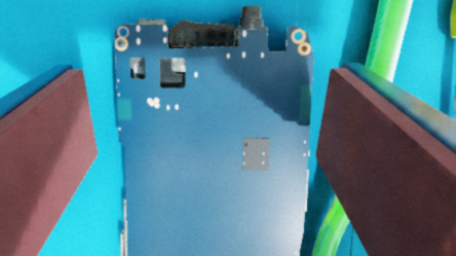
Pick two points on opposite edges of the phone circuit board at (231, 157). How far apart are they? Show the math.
True size ≈ 5.3 cm
Edge pixels: (125, 157), (307, 157)
Size in the image = 307 - 125 = 182 px
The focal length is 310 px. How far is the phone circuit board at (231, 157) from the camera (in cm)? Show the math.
Distance from the camera = focal length × true size / size in the image = 310 × 5.3 / 182 = 9.0 cm
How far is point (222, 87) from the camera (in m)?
0.088
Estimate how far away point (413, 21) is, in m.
0.089
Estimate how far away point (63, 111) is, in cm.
6.2
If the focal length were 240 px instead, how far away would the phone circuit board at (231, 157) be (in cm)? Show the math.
Distance from the camera = focal length × true size / size in the image = 240 × 5.3 / 182 = 7.0 cm
